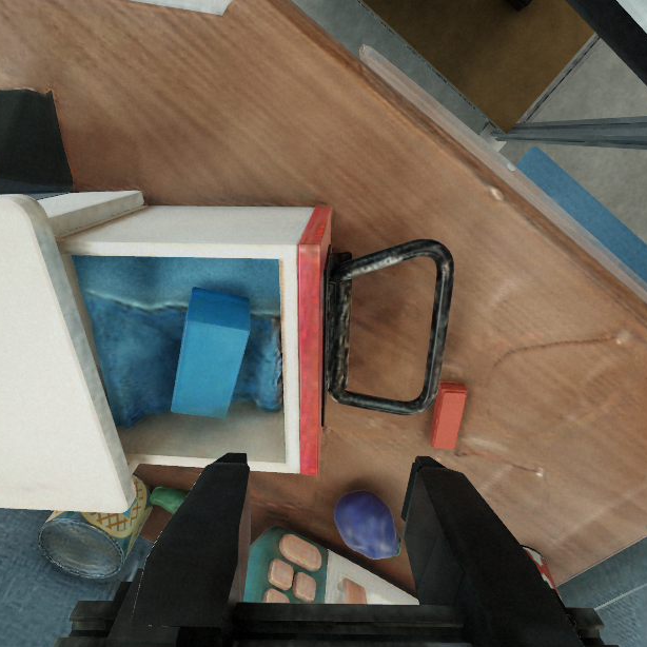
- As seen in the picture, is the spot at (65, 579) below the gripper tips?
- Yes.
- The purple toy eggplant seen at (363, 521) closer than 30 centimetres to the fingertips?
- Yes.
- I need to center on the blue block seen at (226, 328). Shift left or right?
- Left.
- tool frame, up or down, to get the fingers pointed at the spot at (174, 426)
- Down.
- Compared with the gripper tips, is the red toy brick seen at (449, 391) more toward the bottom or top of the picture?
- Top.
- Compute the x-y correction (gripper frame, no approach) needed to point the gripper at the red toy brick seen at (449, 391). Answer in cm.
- Right by 8 centimetres, down by 5 centimetres.
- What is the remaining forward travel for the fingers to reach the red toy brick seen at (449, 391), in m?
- Approximately 0.14 metres.
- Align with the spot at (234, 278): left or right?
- Left.
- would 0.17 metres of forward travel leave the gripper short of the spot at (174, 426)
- No.
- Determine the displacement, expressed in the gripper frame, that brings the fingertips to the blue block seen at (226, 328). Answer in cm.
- Left by 4 centimetres, up by 2 centimetres, forward by 8 centimetres.
